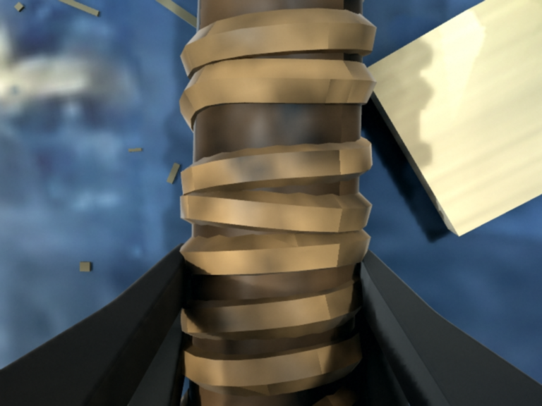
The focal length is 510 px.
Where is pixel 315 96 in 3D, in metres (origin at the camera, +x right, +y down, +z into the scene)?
(0.008, -0.019, 0.093)

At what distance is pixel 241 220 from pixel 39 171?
81 millimetres

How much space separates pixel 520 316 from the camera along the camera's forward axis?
14.5 centimetres

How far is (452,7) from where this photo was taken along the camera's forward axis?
0.14 m

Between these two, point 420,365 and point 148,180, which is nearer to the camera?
point 420,365

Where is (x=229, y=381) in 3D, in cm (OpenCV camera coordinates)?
(-0.8, 3.3, 9.4)

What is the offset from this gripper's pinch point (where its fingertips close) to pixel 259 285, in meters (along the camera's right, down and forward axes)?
(-0.003, 0.001, -0.023)

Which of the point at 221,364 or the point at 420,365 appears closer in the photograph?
the point at 420,365

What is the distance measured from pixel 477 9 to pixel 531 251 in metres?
0.07

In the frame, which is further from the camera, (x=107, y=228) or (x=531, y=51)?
(x=107, y=228)

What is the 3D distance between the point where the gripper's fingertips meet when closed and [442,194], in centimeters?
4.8

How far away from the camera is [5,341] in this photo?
0.489 ft

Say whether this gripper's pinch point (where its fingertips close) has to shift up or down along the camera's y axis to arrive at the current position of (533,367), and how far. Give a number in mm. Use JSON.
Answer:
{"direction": "down", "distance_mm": 32}

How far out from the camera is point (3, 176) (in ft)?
0.48

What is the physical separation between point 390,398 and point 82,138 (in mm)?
105

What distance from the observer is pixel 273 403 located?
9.6cm

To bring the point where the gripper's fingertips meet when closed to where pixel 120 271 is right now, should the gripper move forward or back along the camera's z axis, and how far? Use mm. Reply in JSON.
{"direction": "forward", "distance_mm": 29}

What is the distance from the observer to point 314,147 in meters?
0.09

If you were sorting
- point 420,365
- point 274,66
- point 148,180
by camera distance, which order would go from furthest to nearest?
point 148,180, point 274,66, point 420,365

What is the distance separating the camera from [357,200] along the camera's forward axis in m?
0.10

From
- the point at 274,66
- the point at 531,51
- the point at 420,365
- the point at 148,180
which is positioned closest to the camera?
the point at 420,365

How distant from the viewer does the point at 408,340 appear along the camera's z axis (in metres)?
0.07

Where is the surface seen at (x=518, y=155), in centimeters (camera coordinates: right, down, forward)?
(6.2, -1.2, 12.8)

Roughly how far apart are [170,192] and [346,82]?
6.9 cm

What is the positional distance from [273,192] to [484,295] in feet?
0.27

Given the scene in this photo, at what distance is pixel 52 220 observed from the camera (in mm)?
146
